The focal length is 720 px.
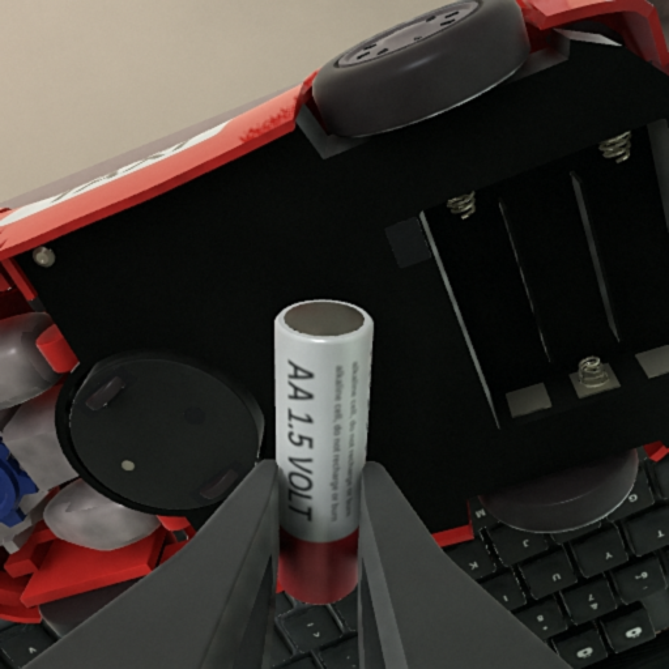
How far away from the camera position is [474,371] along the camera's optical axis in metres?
0.152

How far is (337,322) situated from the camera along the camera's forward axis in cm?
10.0

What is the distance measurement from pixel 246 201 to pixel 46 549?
0.131 m

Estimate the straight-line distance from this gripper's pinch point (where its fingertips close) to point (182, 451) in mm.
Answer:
53

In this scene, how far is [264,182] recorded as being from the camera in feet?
0.433

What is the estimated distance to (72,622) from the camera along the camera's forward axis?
186mm

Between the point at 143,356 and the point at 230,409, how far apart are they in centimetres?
2.1

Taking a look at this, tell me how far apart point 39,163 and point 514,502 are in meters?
0.872

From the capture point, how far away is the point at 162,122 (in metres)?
0.890

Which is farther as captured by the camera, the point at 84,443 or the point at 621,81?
the point at 84,443

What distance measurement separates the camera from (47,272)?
141 mm

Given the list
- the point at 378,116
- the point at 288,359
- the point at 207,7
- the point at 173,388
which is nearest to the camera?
the point at 288,359

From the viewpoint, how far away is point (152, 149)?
198 mm

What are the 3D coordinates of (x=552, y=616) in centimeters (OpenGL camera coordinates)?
(7.7, -9.9, -25.4)

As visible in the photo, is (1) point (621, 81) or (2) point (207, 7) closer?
(1) point (621, 81)

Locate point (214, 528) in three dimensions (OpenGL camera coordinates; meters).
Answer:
(-0.014, -0.023, -0.085)

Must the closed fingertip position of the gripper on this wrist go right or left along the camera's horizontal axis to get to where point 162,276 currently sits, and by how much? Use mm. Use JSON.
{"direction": "left", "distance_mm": 31}

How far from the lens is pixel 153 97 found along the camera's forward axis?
87.6 cm

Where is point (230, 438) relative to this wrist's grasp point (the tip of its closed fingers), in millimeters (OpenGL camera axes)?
(-20, 3, -40)

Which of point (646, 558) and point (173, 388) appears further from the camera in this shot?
point (646, 558)

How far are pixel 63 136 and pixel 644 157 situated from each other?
864 mm

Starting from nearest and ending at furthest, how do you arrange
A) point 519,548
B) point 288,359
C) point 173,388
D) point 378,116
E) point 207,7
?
point 288,359 → point 378,116 → point 173,388 → point 519,548 → point 207,7

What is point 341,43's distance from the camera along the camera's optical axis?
2.876ft

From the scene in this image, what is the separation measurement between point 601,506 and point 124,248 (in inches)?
4.59

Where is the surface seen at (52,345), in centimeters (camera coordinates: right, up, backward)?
(-6.0, -0.2, -15.2)

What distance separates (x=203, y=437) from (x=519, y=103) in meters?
0.093

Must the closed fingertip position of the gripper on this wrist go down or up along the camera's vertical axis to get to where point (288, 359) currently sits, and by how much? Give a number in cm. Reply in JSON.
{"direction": "up", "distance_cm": 2.2}
